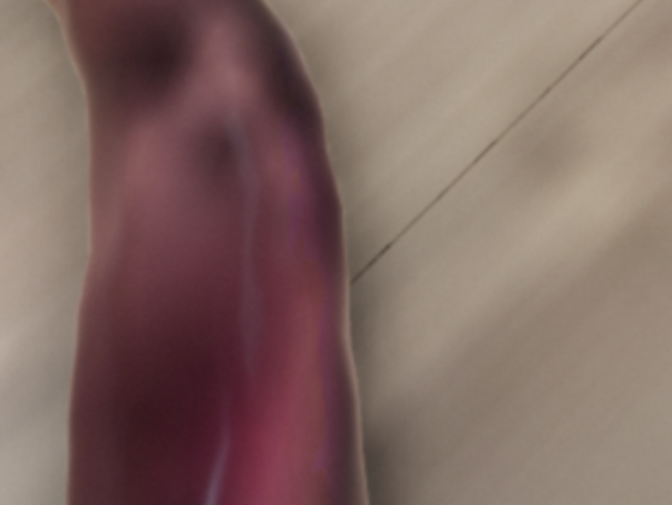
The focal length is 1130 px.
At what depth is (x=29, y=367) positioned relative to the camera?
0.161 meters

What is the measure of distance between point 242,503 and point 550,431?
5.8cm

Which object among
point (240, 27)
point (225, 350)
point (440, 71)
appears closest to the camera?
point (225, 350)

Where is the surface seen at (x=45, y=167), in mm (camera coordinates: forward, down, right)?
(171, -13, -45)

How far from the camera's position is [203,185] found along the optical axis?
13.7 centimetres

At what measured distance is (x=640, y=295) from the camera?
171 millimetres

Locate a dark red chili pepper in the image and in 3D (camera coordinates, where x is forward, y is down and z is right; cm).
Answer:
[183, 229], at (13.5, -0.3, -1.8)

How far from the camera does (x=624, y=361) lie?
0.167 meters

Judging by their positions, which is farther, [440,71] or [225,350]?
[440,71]

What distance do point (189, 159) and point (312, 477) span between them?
41 mm

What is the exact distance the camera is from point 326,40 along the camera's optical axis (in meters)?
0.181

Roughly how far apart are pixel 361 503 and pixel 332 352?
18 mm

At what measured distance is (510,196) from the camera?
17.4cm

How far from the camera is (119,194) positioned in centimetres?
14.1

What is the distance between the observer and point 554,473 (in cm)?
16.2

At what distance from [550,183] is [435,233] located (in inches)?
0.77

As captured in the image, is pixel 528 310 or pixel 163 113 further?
pixel 528 310

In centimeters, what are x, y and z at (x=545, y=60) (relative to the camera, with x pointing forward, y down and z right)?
(18.2, -3.1, 3.3)
